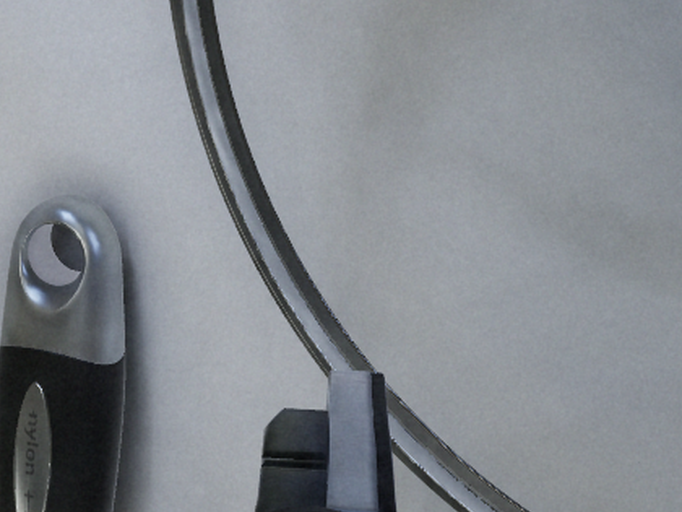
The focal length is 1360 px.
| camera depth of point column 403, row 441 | 233 millimeters |
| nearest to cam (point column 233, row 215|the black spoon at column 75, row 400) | point column 233, row 215 |
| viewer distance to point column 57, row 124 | 305 millimeters |
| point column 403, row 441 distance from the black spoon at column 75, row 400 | 96 millimeters |
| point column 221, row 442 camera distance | 317 millimeters |
